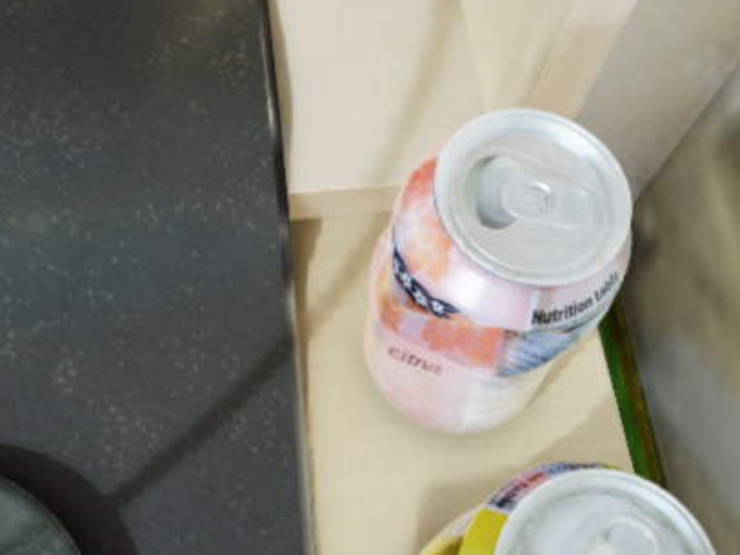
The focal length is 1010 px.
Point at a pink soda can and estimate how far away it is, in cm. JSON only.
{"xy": [539, 257], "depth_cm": 26.7}
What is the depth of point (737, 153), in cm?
89.1
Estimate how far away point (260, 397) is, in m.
0.364
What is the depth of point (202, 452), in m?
0.356
